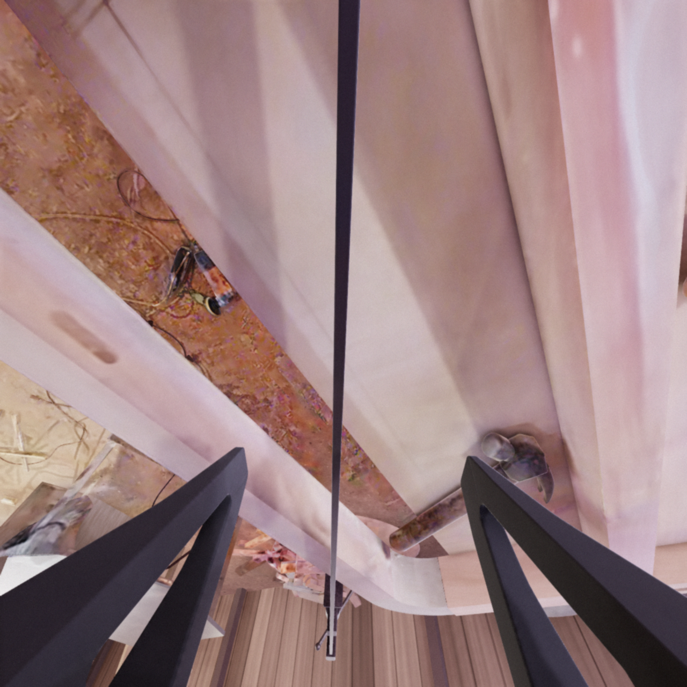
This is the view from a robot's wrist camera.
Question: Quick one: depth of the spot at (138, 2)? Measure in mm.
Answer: 162 mm

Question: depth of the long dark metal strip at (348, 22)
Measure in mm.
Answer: 78 mm

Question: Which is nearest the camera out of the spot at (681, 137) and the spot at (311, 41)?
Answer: The spot at (681, 137)

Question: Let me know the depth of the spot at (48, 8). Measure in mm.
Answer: 165 mm

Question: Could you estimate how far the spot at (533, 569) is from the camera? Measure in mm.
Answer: 493 mm

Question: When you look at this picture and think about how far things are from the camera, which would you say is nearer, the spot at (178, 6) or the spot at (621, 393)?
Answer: The spot at (178, 6)

